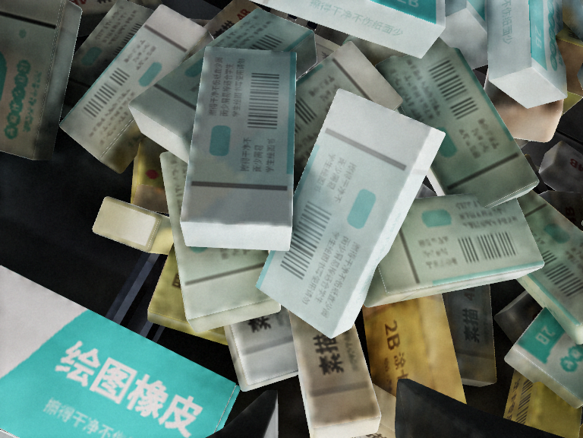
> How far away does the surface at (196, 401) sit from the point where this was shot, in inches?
5.4 inches
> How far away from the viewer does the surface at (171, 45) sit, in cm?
16.9 centimeters
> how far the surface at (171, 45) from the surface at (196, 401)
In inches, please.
4.3 inches
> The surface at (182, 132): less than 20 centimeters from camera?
yes
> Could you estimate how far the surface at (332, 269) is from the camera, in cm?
12.4 centimeters
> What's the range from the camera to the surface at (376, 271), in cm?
12.7 centimeters
